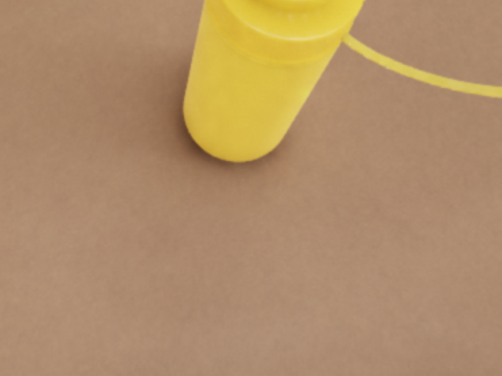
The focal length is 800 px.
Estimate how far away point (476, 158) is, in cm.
45.9
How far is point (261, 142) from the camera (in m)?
0.416
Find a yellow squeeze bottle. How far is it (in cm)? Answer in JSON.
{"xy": [268, 99], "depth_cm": 35.3}
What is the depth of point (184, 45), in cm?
47.7
